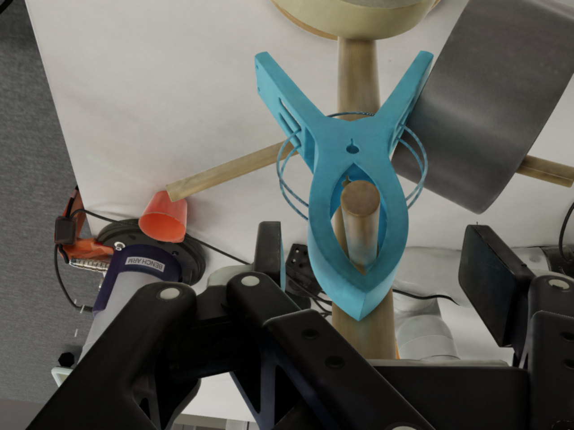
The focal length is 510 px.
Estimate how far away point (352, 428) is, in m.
0.074
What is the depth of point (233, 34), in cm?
46.1
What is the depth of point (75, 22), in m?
0.463
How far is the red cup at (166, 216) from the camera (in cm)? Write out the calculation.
True span ≈ 5.2 cm
Endpoints: (145, 208), (186, 225)
Span in the image = √((186 − 145)² + (225 − 208)²) = 44 px
Distance from the camera = focal length × true span / span in the image = 510 × 5.2 / 44 = 60.3 cm
